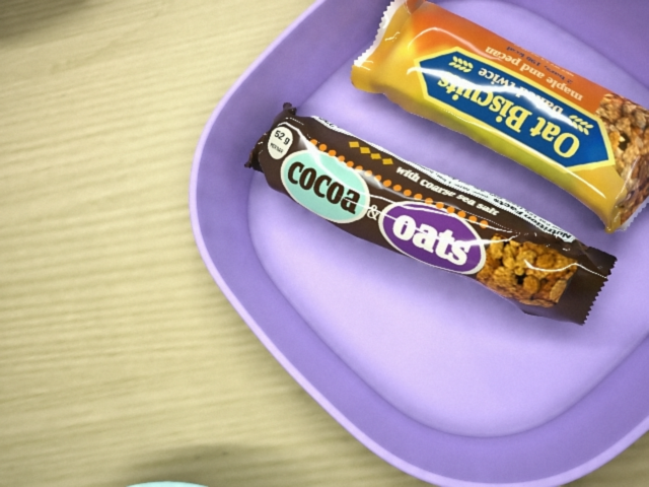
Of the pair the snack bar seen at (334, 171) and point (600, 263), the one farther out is the snack bar seen at (334, 171).
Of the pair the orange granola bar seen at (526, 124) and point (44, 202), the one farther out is point (44, 202).
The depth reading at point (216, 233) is 21.5 cm.
